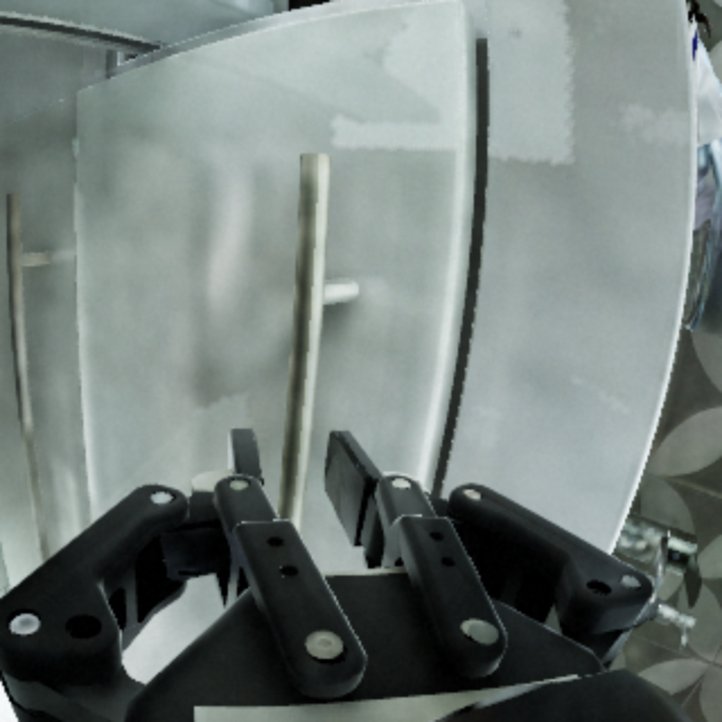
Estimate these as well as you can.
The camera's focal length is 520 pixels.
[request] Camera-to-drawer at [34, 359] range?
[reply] 13.1 inches
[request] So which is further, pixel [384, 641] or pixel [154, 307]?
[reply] Pixel [154, 307]
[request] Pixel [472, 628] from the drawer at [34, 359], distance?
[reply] 14.7 inches
